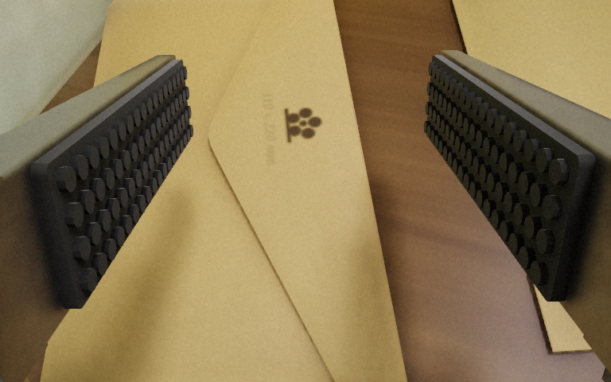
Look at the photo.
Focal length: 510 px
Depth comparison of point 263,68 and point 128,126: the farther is point 263,68.
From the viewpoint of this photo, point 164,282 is 166 mm away.
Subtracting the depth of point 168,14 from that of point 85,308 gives -76 mm.
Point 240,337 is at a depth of 153 mm.
